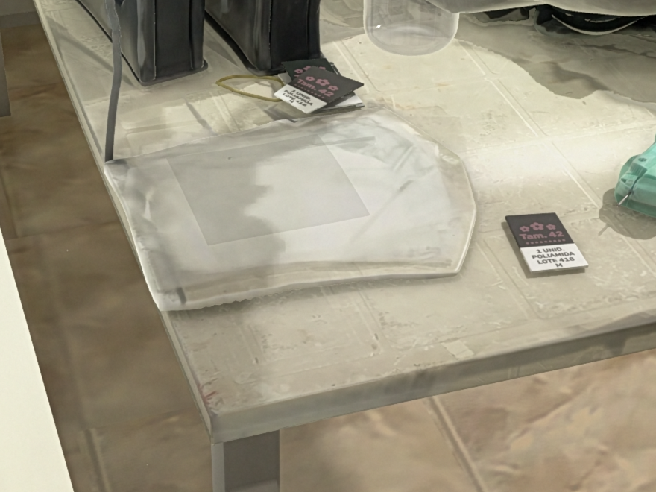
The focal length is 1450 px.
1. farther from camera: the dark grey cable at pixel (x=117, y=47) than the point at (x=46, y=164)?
nope
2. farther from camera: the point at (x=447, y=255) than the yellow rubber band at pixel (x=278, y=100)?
nope
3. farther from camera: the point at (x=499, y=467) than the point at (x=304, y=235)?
yep
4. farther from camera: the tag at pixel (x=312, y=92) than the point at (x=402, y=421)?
nope
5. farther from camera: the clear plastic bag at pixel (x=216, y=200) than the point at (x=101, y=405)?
nope
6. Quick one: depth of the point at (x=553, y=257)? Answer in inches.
40.2 in
